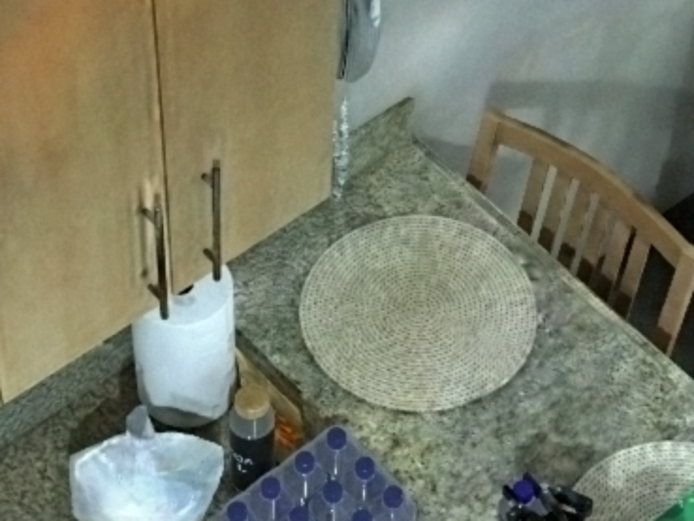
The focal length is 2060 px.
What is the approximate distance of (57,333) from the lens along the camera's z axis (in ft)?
8.546

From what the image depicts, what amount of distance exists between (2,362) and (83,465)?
56.2 cm

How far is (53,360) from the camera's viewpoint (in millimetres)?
2639

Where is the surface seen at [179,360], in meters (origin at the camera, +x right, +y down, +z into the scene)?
(-0.257, 0.153, 3.157)

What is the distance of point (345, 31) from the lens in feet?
10.347

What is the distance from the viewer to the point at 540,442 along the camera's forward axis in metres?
3.172

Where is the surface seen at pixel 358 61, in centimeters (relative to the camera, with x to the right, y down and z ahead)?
(1.7, -30.7, 318.8)

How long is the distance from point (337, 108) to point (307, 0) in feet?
2.763

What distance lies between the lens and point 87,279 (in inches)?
101.26

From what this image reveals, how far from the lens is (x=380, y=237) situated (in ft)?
11.181

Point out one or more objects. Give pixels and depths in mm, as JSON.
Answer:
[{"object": "round woven placemat", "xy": [425, 294], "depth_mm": 3339}, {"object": "wooden cabinet door", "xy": [76, 202], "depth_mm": 2450}, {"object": "white plastic bag", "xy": [155, 476], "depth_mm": 3095}]

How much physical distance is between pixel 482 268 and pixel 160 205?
0.971 m

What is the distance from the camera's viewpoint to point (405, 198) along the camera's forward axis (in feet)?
11.373

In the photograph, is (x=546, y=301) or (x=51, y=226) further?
(x=546, y=301)

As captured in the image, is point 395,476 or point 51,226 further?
point 395,476

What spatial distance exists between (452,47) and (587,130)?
645 mm

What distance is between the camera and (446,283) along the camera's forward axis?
335.4cm

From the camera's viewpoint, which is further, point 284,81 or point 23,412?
point 23,412
